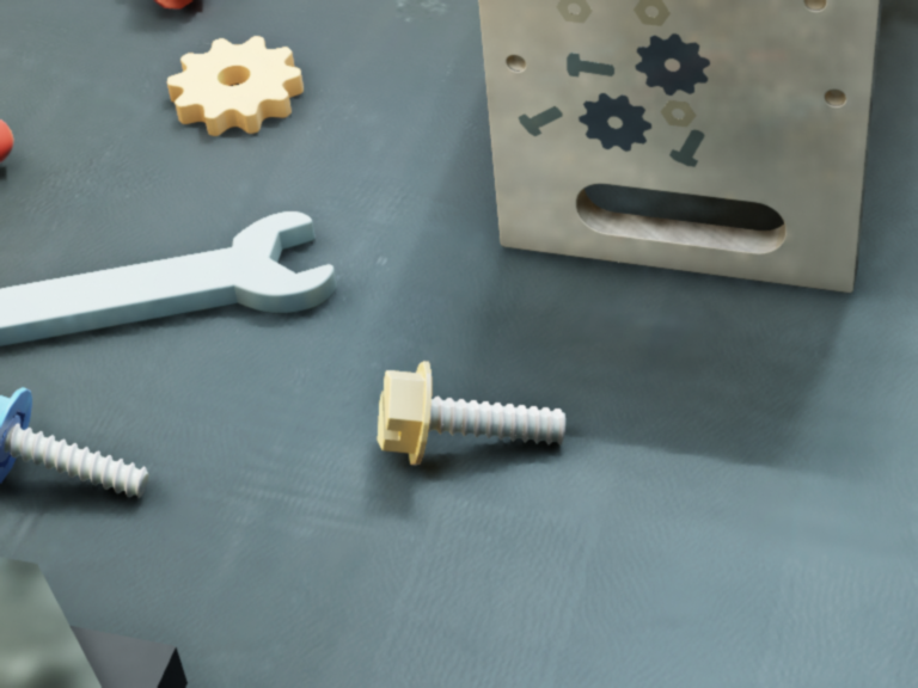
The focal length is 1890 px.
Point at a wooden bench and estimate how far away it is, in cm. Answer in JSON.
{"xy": [597, 73], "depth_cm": 62.2}
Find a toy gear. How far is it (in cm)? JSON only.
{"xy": [202, 85], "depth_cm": 75.8}
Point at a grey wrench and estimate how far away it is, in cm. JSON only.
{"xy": [36, 307], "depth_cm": 67.2}
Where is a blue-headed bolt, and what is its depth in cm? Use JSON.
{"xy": [29, 447], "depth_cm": 61.4}
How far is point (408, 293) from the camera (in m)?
0.678
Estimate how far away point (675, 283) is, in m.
0.671
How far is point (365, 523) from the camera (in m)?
0.605
